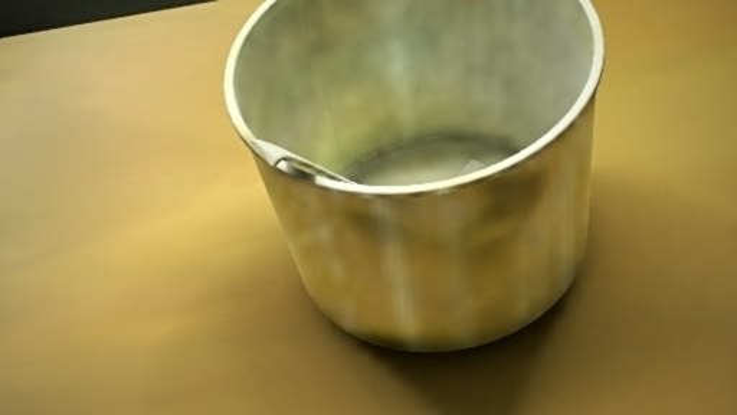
Estimate the extra distance from the camera to point (32,127) compared with point (657,398). Report lengths in mm.
Roughly 153mm.
Where along the depth axis is point (636,101), counting from the camera? Report lengths in mm.
The camera is 695mm from point (636,101).
Depth estimate for point (636,224), please. Report lengths in mm.
It's roughly 646mm from the lens.
In this picture, how far from the camera is point (364,7)? Report lengths in mm.
About 644mm from the camera.
distance from point (364,7) to point (636,224)? Report lengths in mm.
Roughly 139mm.
From this vantage point, how far off is point (242,202)? Report lengths in mm.
Close to 687mm.
Under 910mm from the camera, point (123,159)?
Yes
Work out how far point (636,101) is from point (242,202). Report lengths in mm.
My estimate is 175mm.
